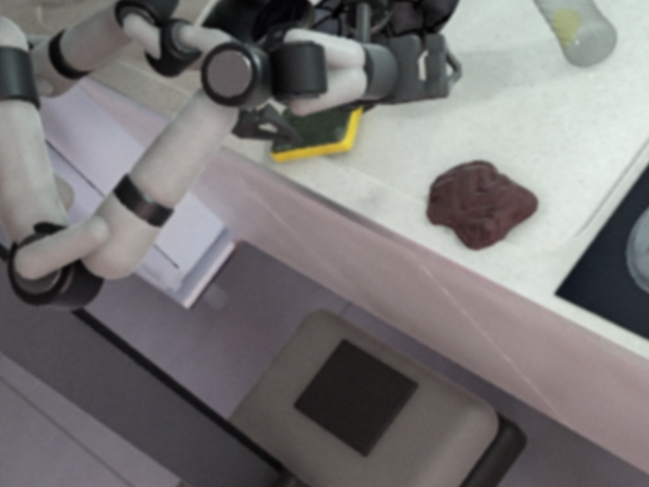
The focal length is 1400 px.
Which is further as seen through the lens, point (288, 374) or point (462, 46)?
point (288, 374)

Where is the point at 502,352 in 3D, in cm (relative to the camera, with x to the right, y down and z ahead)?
(25.4, 15.6, 200.8)

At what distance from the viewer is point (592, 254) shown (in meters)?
1.471

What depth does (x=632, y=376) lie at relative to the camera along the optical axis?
1.594 meters

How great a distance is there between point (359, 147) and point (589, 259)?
401 millimetres

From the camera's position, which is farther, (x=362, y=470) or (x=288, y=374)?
(x=288, y=374)

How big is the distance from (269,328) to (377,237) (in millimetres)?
1008

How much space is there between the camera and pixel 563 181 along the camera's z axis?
5.111 feet

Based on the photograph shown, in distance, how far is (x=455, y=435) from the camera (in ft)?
7.315

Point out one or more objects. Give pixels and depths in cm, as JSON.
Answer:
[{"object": "brown cloth", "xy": [504, 202], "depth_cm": 155.9}]

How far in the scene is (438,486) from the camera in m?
2.218

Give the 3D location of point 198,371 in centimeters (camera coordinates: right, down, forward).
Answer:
(-26.1, 26.5, 290.0)

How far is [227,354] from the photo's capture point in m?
2.881

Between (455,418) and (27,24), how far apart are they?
0.973 metres

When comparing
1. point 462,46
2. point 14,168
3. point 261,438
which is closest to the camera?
point 14,168

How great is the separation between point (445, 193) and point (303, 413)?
886 millimetres

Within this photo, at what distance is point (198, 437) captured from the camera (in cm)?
211.8

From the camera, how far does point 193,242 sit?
2.860m
